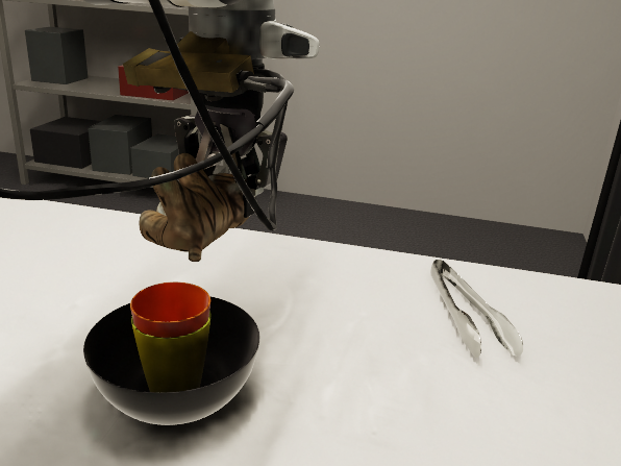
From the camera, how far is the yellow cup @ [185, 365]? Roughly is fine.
about 23 inches
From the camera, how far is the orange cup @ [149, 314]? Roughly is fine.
about 24 inches
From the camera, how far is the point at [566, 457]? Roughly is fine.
about 22 inches
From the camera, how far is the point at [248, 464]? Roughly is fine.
about 21 inches
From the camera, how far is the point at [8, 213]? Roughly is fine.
about 40 inches
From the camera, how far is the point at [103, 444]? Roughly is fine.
about 22 inches
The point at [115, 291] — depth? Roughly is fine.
about 32 inches
